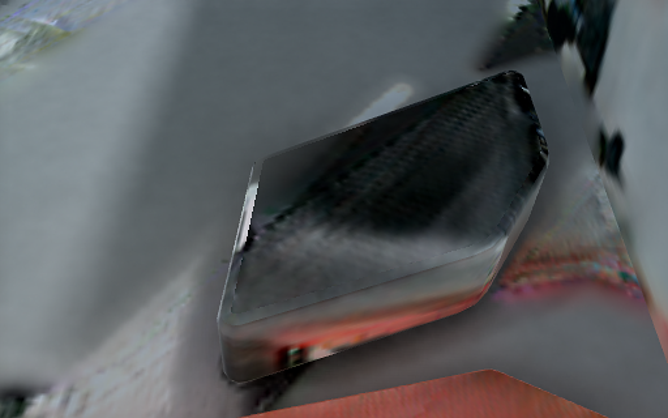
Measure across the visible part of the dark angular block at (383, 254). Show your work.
Actual size ≈ 5.5 cm
Edges: (340, 129), (410, 329)
Size in the image = √((410 − 340)² + (329 − 129)²) = 212 px
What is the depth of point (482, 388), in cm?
13.3
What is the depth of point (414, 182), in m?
0.17
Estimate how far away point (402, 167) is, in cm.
16.9
